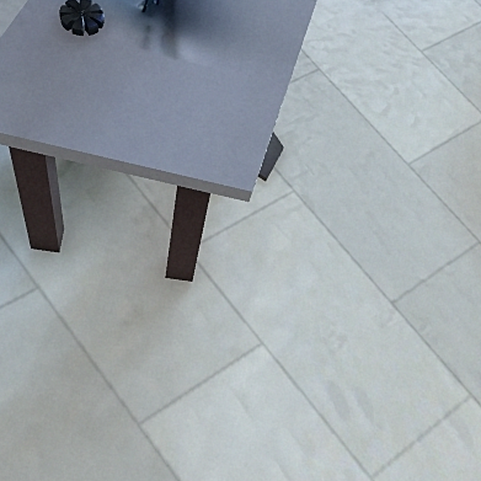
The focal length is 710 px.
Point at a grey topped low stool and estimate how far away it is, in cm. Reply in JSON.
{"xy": [181, 28], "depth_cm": 58.3}
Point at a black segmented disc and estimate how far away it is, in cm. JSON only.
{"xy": [86, 21], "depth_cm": 55.7}
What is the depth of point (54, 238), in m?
0.692
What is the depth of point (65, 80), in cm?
54.0
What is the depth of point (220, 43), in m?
0.585
